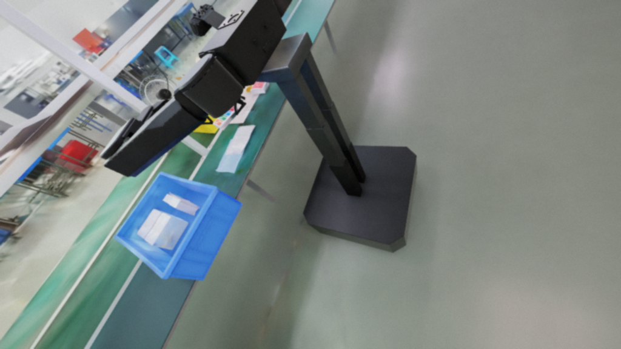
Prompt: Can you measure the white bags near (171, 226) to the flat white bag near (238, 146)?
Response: Around 49.5 cm

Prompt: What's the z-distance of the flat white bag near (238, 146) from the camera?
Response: Around 113.9 cm

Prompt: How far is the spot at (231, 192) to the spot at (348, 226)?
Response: Around 65.4 cm

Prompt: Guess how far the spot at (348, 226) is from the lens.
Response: Around 118.3 cm

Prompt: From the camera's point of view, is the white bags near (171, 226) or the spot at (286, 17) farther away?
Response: The spot at (286, 17)

